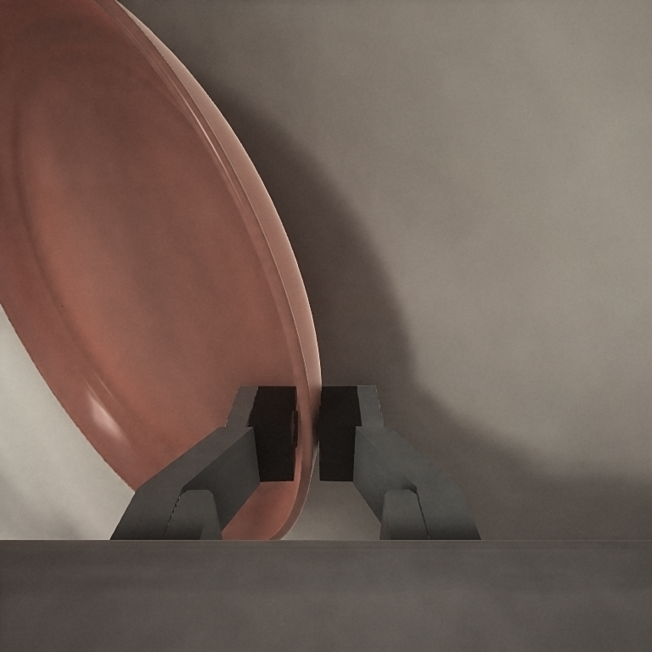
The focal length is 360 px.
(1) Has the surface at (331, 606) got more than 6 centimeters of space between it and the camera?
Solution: No
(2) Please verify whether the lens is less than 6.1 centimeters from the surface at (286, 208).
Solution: No
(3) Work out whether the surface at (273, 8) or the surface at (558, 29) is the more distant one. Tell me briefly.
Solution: The surface at (273, 8) is deeper.
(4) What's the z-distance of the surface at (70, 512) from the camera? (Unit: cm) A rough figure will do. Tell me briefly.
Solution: 37 centimeters.
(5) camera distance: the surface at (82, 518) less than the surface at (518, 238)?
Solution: No
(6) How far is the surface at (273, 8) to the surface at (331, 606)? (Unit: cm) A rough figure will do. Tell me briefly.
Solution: Estimated: 12 centimeters.
